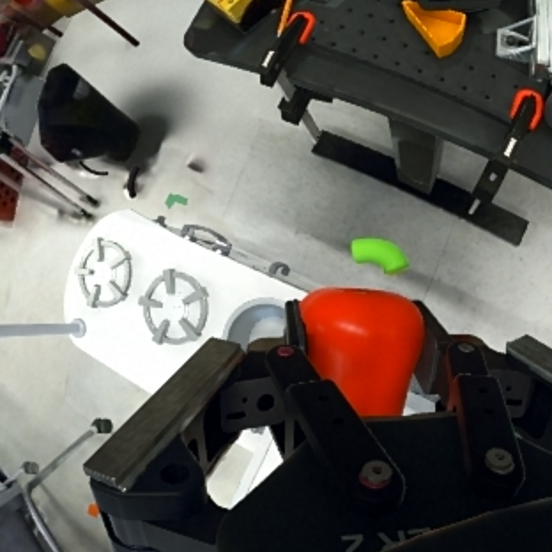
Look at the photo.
Let me know whether pixel [133, 128] is farther from the camera than 65 cm. Return a boolean. true
Let me know whether the orange yellow wedge dish seen at [444, 30] is farther from the camera than 60 cm. Return a boolean. false
Let me know whether pixel [112, 131] is farther from the camera than 50 cm. Return a boolean. true
Let me know whether pixel [89, 282] is farther from the camera than 50 cm. Return a boolean. true
